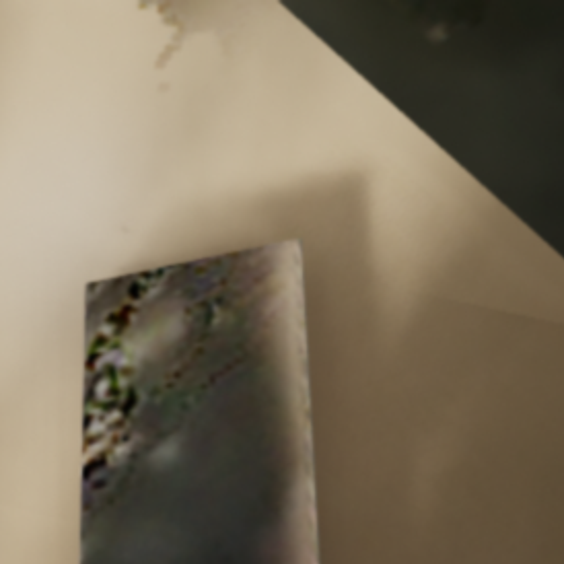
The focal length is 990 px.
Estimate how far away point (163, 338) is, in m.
0.105
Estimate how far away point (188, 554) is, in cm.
9.7
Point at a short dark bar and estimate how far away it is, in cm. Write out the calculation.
Position in the image: (206, 470)
Edge pixels: (82, 415), (310, 415)
Span in pixels = 310 - 82 = 228 px
Real span ≈ 2.4 cm
Distance = focal length · real span / span in pixels = 990 · 2.4 / 228 = 10.4 cm
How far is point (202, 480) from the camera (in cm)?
10.0
